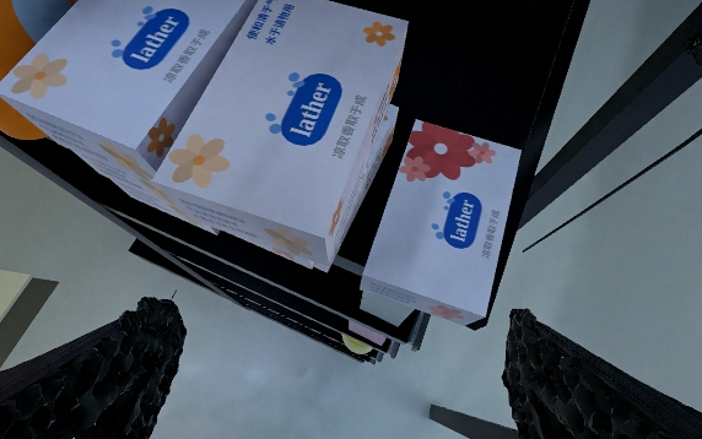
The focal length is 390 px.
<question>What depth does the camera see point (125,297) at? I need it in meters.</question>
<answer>Roughly 1.316 m</answer>
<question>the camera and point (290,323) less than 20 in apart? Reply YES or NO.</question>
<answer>NO</answer>
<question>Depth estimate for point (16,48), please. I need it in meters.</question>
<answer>Roughly 0.157 m</answer>
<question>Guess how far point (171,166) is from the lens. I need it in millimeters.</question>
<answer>Roughly 128 mm</answer>
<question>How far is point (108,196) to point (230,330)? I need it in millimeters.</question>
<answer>Roughly 906 mm</answer>
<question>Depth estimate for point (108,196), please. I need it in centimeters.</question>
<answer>Roughly 47.4 cm</answer>
